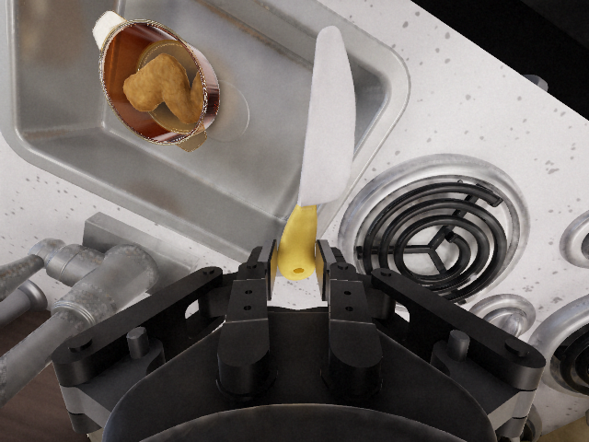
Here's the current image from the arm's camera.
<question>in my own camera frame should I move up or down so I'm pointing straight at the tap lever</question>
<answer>Down.</answer>
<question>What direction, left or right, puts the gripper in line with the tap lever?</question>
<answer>Left.</answer>
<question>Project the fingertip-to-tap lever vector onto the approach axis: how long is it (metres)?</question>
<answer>Roughly 0.005 metres.</answer>
